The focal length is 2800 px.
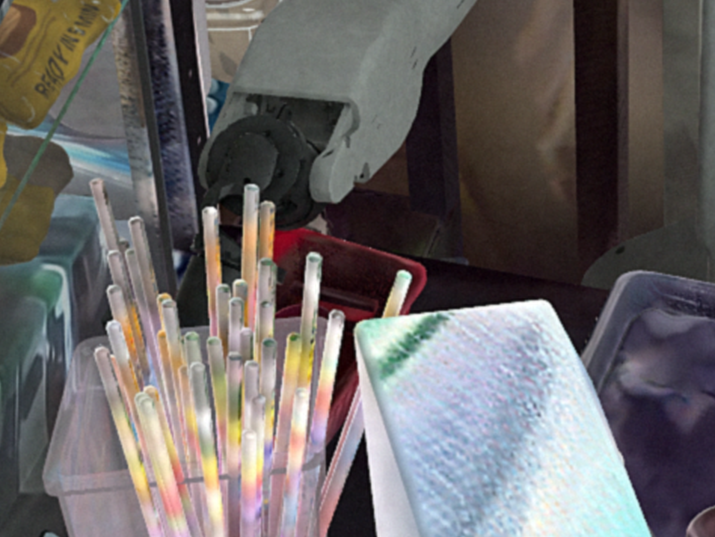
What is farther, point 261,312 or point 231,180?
point 231,180

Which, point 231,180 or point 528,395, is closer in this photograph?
point 528,395

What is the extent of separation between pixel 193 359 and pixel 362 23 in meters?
0.63

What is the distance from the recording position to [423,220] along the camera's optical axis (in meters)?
2.72

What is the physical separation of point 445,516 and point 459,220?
158.7 cm

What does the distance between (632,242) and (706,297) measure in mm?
679

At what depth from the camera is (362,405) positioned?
48.92 inches

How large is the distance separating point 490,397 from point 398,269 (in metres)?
0.72

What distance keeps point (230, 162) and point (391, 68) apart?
0.455ft

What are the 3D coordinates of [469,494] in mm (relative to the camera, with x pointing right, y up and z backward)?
(48, -95, -1184)

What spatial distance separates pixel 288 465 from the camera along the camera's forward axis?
4.068 feet

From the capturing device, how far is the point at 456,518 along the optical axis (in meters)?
1.18

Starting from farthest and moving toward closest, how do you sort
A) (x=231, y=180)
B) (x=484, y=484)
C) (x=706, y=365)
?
(x=706, y=365) > (x=231, y=180) > (x=484, y=484)

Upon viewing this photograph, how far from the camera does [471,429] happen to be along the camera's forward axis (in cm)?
120.4

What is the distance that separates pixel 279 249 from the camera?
1.97 meters

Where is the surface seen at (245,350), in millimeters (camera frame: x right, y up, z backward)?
(-49, -36, -1222)

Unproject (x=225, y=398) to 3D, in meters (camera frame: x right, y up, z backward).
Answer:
(-0.058, -0.058, -1.237)

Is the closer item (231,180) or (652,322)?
(231,180)

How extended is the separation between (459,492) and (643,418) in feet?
2.18

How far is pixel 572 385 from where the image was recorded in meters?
1.22

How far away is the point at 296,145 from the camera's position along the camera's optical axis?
1.72 metres

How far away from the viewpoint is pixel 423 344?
1232 millimetres

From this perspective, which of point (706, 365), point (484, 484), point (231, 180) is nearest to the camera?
point (484, 484)
